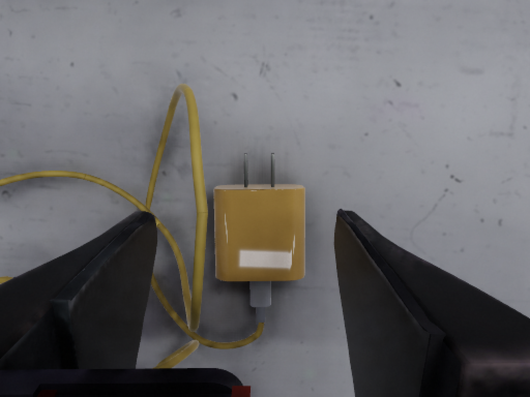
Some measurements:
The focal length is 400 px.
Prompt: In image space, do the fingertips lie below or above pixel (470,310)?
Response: Above

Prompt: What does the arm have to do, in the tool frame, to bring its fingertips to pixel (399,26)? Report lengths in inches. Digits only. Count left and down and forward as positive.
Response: (-2.9, -3.2, 3.3)

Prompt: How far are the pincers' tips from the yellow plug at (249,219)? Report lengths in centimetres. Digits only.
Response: 4.0

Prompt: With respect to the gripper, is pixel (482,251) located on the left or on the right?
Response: right

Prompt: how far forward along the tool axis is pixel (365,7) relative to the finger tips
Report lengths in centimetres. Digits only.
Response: 8.5

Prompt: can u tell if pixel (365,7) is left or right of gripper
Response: right

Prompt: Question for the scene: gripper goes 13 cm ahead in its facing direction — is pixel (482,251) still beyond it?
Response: No

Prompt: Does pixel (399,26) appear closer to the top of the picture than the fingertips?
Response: Yes

